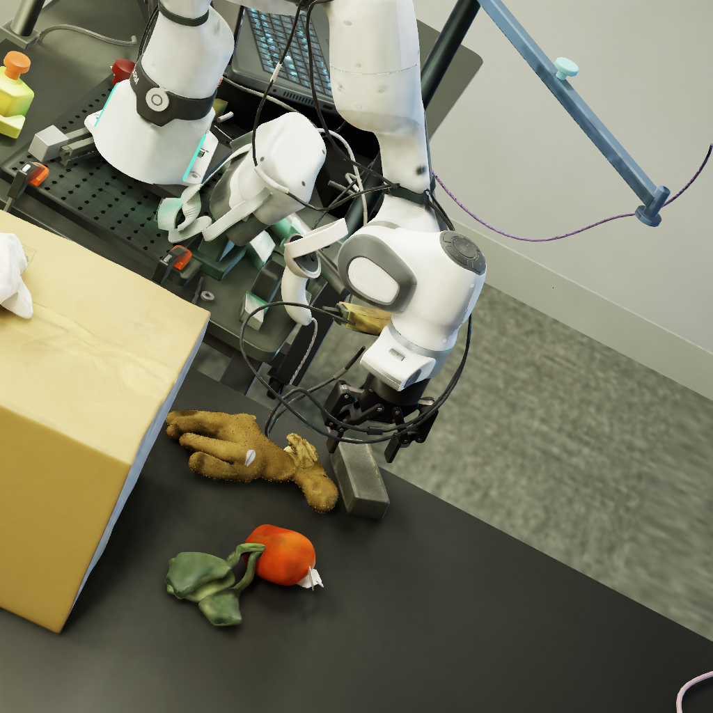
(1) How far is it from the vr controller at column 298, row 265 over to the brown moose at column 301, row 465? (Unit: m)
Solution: 0.31
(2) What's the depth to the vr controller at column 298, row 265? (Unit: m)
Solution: 3.31
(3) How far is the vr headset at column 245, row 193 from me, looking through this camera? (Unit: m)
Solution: 3.27
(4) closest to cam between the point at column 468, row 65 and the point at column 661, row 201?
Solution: point at column 661, row 201
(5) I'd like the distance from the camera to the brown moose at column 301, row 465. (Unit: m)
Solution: 3.15
